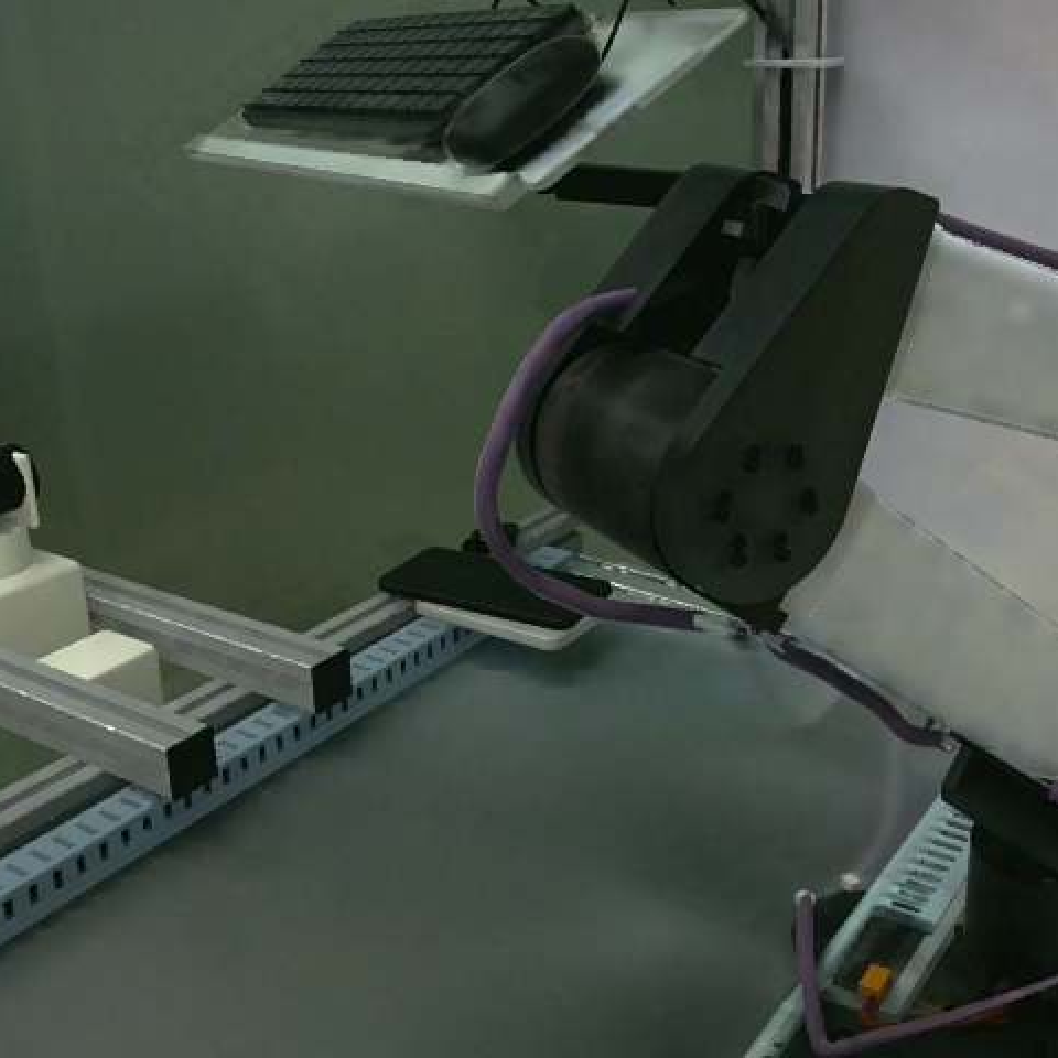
the computer mouse at pixel (563, 73) length	0.103m
object width the computer mouse at pixel (563, 73)	0.043m
estimated depth of the computer mouse at pixel (563, 73)	0.758m
